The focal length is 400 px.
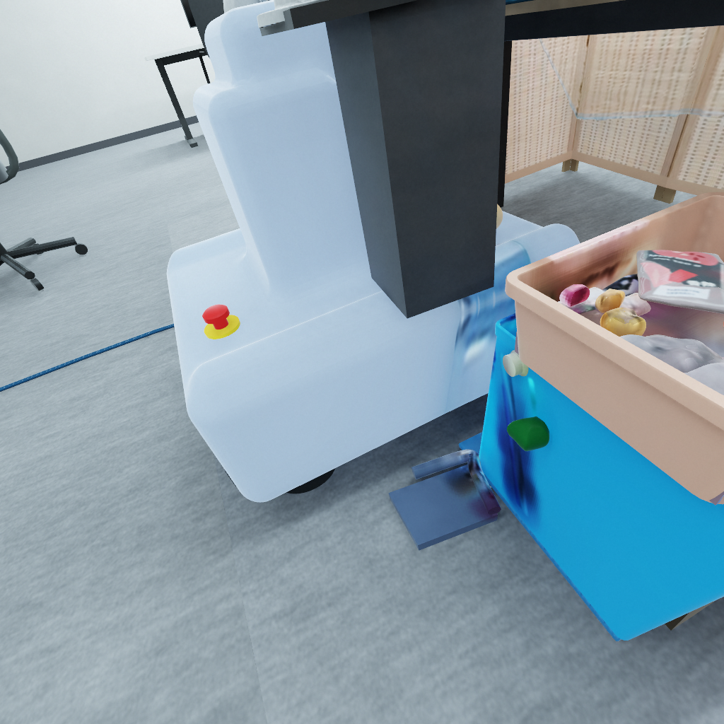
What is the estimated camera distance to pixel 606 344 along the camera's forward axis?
0.336 m

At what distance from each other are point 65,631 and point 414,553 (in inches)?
24.07

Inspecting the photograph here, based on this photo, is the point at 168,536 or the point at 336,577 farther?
the point at 168,536

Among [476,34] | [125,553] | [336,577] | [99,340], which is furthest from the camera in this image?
[99,340]

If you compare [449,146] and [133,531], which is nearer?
[449,146]

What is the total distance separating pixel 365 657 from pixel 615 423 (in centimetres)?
48.4

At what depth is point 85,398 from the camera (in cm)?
117.9

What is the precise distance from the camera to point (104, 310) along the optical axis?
1.596 metres

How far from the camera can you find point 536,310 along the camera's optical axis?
1.314ft

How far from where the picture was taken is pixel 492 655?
1.844 ft

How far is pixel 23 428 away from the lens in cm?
112.3

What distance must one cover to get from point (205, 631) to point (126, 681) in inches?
4.90

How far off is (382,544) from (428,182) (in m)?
0.579

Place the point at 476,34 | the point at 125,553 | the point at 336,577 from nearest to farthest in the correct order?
the point at 476,34, the point at 336,577, the point at 125,553

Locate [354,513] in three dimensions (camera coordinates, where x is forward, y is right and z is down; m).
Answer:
(0.758, -0.014, 0.285)

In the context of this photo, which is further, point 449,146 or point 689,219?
point 689,219

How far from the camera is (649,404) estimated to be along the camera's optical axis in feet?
1.096

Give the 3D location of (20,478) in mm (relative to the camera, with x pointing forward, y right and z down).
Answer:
(981, -829, 283)

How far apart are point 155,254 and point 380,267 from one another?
68.28 inches

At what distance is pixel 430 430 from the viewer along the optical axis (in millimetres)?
871

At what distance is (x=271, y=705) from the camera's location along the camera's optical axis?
1.850 ft

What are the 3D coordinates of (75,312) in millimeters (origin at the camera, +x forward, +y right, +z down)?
(1628, -1157, -201)

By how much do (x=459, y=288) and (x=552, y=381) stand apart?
19.1 centimetres
